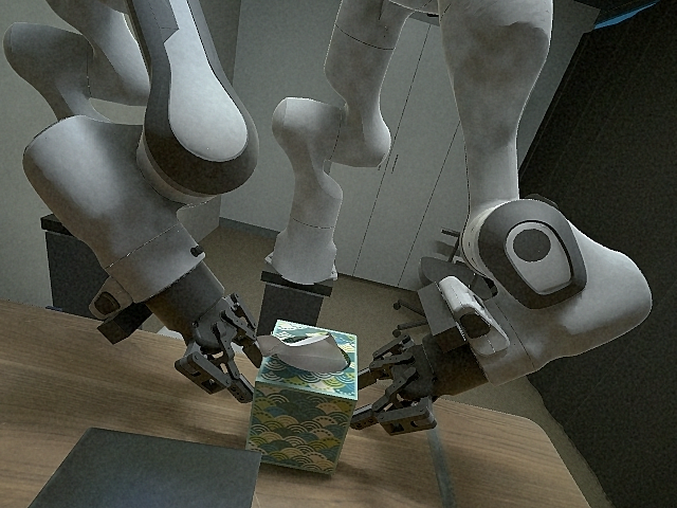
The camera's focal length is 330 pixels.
Which is closer to the camera if you compare point x=505, y=215 and point x=614, y=400?
a. point x=505, y=215 b. point x=614, y=400
-> a.
Which is closer to the camera if you compare point x=380, y=333 and point x=475, y=459?
a. point x=475, y=459 b. point x=380, y=333
-> a.
Which is closer to the camera if you compare point x=658, y=294 and point x=543, y=270?
a. point x=543, y=270 b. point x=658, y=294
-> a.
